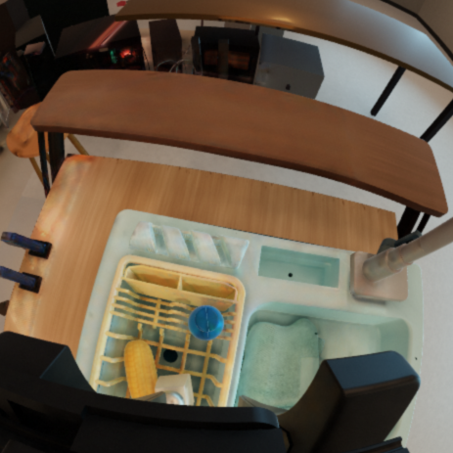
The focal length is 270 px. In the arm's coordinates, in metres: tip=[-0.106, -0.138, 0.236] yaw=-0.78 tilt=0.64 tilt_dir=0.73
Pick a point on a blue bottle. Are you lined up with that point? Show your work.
Blue bottle: at (209, 316)
Going straight down, the gripper lands at: (200, 368)
Error right in the picture ≈ 0.004 m
Error up in the picture ≈ 0.053 m
Picture right, in the arm's axes = (cos(yaw), sin(yaw)) = (cos(-0.78), sin(-0.78)) = (0.711, -0.703)
Picture up, in the arm's axes = (-sin(yaw), cos(yaw)) = (0.703, 0.711)
Move = error right × picture right + error up × picture up = 0.004 × (0.711, -0.703) + 0.053 × (0.703, 0.711) = (0.040, 0.035) m
Target = tip + move = (-0.106, -0.138) + (0.040, 0.035) = (-0.066, -0.103) m
Distance to move = √(0.040² + 0.035²) = 0.053 m
Lined up (within 0.02 m)? 0.053 ≥ 0.02, so no
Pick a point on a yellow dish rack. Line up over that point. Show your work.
Yellow dish rack: at (183, 279)
Going straight down, the gripper lands at: (200, 368)
Error right in the picture ≈ -0.021 m
Error up in the picture ≈ 0.093 m
Picture right, in the arm's axes = (cos(yaw), sin(yaw)) = (cos(-0.78), sin(-0.78)) = (0.711, -0.703)
Picture up, in the arm's axes = (-sin(yaw), cos(yaw)) = (0.703, 0.711)
Move = error right × picture right + error up × picture up = -0.021 × (0.711, -0.703) + 0.093 × (0.703, 0.711) = (0.050, 0.081) m
Target = tip + move = (-0.106, -0.138) + (0.050, 0.081) = (-0.056, -0.057) m
Distance to move = √(0.050² + 0.081²) = 0.095 m
Lined up before moving (within 0.02 m)? 0.095 ≥ 0.02, so no
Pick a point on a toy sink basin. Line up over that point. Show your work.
Toy sink basin: at (343, 320)
Going straight down, the gripper lands at: (200, 368)
Error right in the picture ≈ 0.177 m
Error up in the picture ≈ 0.054 m
Picture right, in the arm's axes = (cos(yaw), sin(yaw)) = (cos(-0.78), sin(-0.78)) = (0.711, -0.703)
Picture up, in the arm's axes = (-sin(yaw), cos(yaw)) = (0.703, 0.711)
Move = error right × picture right + error up × picture up = 0.177 × (0.711, -0.703) + 0.054 × (0.703, 0.711) = (0.164, -0.086) m
Target = tip + move = (-0.106, -0.138) + (0.164, -0.086) = (0.058, -0.224) m
Distance to move = √(0.164² + (-0.086)²) = 0.185 m
Lined up before moving (within 0.02 m)? 0.185 ≥ 0.02, so no
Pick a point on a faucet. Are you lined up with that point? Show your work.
Faucet: at (384, 290)
Going straight down, the gripper lands at: (200, 368)
Error right in the picture ≈ 0.202 m
Error up in the picture ≈ 0.082 m
Picture right, in the arm's axes = (cos(yaw), sin(yaw)) = (cos(-0.78), sin(-0.78)) = (0.711, -0.703)
Picture up, in the arm's axes = (-sin(yaw), cos(yaw)) = (0.703, 0.711)
Move = error right × picture right + error up × picture up = 0.202 × (0.711, -0.703) + 0.082 × (0.703, 0.711) = (0.201, -0.084) m
Target = tip + move = (-0.106, -0.138) + (0.201, -0.084) = (0.095, -0.222) m
Distance to move = √(0.201² + (-0.084)²) = 0.218 m
Lined up (within 0.02 m)? 0.218 ≥ 0.02, so no
